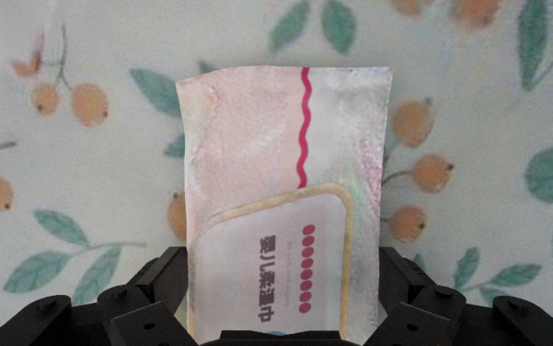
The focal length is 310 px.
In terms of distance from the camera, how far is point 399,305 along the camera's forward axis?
8.1 cm

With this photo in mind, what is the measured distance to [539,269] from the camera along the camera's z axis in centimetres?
16.0

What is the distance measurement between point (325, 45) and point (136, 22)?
0.311 ft

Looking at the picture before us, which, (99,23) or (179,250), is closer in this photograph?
(179,250)

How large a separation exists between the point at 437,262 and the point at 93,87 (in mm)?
201

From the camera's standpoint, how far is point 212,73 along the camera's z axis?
12.7cm

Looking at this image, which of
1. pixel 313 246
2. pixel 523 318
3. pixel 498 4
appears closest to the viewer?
pixel 523 318

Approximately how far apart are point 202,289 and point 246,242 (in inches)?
1.08

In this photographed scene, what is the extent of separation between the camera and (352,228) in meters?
0.12

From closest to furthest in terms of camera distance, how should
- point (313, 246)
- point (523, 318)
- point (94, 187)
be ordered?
point (523, 318), point (313, 246), point (94, 187)

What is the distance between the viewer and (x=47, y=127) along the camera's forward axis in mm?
166

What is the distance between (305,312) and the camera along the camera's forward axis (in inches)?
4.93

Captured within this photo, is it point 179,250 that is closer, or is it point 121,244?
point 179,250

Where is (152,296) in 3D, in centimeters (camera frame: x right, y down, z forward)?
(-4.2, 4.2, 10.5)

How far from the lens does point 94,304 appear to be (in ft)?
0.33

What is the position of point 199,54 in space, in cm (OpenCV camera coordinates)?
(-3.9, -5.9, 15.5)

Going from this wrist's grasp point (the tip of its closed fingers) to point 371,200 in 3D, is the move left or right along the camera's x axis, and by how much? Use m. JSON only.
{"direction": "right", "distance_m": 0.036}

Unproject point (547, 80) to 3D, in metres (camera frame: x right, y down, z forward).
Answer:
(0.127, -0.043, 0.146)

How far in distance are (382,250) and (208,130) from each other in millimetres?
90

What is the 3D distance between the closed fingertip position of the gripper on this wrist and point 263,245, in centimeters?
3.0

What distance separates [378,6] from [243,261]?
131 mm

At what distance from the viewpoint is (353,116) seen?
4.84 inches

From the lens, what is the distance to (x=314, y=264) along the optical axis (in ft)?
0.40

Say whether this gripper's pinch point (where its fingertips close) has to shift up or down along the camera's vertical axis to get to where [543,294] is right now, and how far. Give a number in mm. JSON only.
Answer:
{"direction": "down", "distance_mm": 21}

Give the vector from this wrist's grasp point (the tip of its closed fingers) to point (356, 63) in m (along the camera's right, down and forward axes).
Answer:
(0.037, -0.095, 0.003)

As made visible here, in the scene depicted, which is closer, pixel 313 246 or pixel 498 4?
pixel 313 246

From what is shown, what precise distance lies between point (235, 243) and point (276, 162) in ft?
0.12
